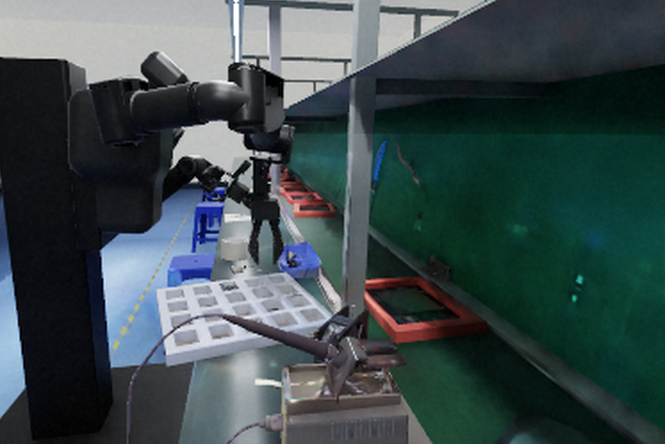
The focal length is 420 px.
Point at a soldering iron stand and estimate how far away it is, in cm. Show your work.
Position in the image: (375, 387)
Edge pixels: (281, 380), (388, 369)
Span in the image = √((388 − 281)² + (380 − 369)²) = 108 px
Real span ≈ 14.9 cm
Distance = focal length × real span / span in the image = 420 × 14.9 / 108 = 57.9 cm
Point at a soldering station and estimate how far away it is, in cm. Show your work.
Position in the image: (380, 434)
Edge pixels: (282, 433), (407, 433)
Span in the image = 407 − 282 = 125 px
Real span ≈ 15.2 cm
Distance = focal length × real span / span in the image = 420 × 15.2 / 125 = 51.1 cm
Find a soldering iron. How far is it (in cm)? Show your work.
Position in the image: (255, 327)
Edge pixels: (223, 316), (336, 354)
Span in the image = √((336 − 223)² + (354 − 316)²) = 119 px
Real span ≈ 15.1 cm
Distance = focal length × real span / span in the image = 420 × 15.1 / 119 = 53.3 cm
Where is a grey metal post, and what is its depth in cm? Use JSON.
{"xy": [357, 245], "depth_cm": 87.0}
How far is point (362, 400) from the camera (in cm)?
51.2
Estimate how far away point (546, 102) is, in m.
0.895
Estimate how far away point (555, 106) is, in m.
0.868
